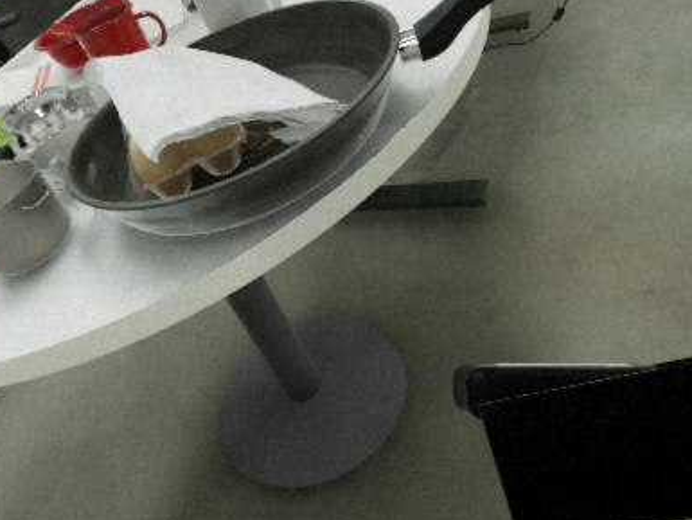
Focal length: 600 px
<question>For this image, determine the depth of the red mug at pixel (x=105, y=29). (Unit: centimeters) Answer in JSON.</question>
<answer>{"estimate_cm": 71.0}</answer>
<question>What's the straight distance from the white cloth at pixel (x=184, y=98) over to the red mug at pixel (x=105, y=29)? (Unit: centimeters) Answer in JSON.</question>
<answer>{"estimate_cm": 38.6}</answer>
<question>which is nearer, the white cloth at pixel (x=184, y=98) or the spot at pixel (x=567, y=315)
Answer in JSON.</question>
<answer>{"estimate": "white cloth at pixel (x=184, y=98)"}</answer>
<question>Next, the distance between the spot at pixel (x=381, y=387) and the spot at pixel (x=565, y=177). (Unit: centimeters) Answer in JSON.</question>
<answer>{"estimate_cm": 68.9}</answer>
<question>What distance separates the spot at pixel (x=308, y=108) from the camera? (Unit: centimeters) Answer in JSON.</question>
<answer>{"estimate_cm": 44.8}</answer>
